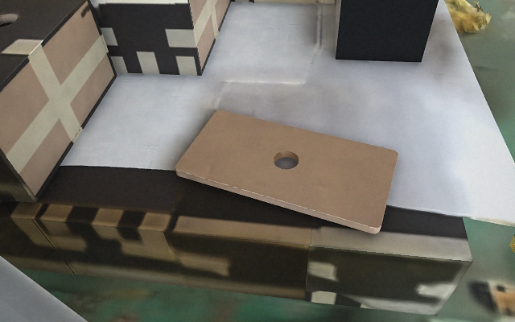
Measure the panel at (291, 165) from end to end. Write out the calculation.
Physical size ≈ 20.4 cm
Opposite edges: (195, 138), (389, 193)
Apparent size = √((389 - 195)² + (193 - 138)²) = 202 px
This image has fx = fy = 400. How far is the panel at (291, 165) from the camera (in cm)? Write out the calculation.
Distance = focal length · physical size / apparent size = 400 · 20.4 / 202 = 40.4 cm
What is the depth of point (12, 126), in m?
0.353
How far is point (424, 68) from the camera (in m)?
0.513
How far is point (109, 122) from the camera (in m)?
0.469
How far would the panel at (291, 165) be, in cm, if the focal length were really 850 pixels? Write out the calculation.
Distance = focal length · physical size / apparent size = 850 · 20.4 / 202 = 85.8 cm
